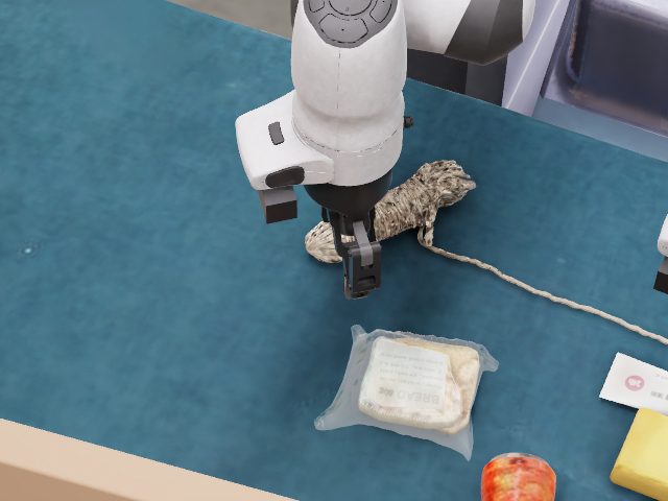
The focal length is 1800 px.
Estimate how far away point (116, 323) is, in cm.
173.0
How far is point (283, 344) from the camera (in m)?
1.716
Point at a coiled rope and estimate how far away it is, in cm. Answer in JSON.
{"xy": [401, 209], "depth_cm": 175.8}
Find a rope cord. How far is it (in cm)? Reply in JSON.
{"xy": [663, 340], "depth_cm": 171.4}
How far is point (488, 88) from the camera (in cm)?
208.8
